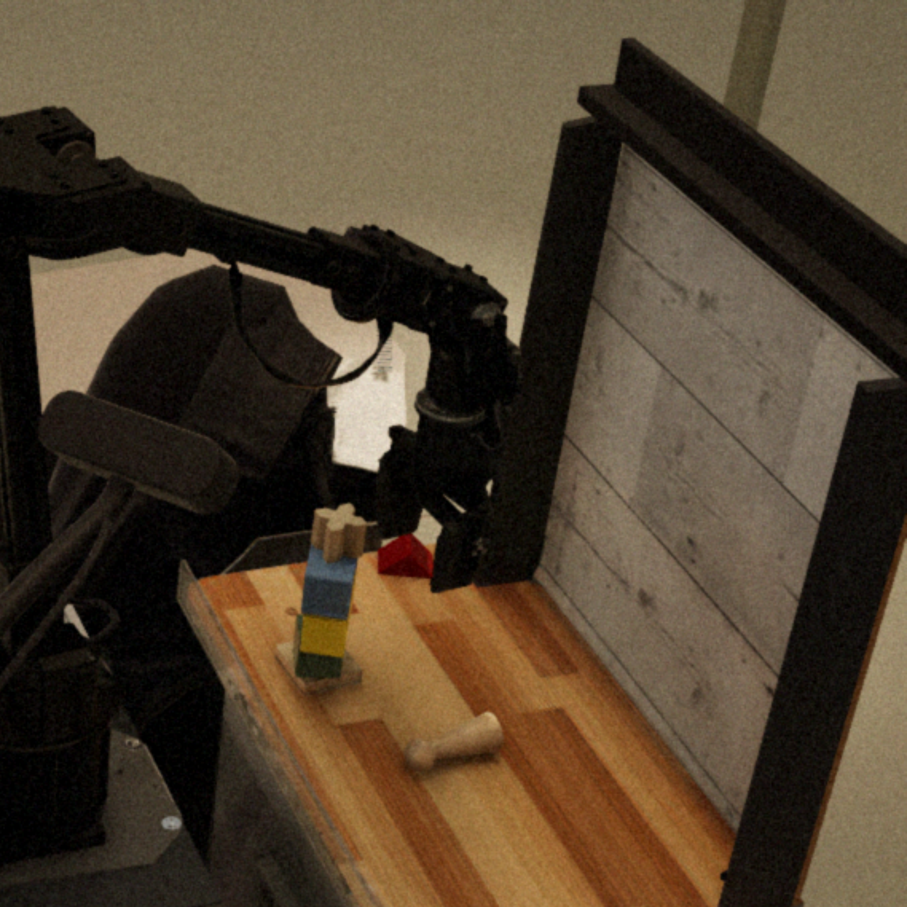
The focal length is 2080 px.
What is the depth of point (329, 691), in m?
1.336
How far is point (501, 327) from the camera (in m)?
1.140
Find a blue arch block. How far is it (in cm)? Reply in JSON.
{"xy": [335, 592], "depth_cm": 127.2}
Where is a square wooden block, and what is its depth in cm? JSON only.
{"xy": [310, 686], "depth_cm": 132.5}
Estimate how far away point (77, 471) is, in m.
1.579
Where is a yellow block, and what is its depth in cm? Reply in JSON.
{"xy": [325, 641], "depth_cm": 129.1}
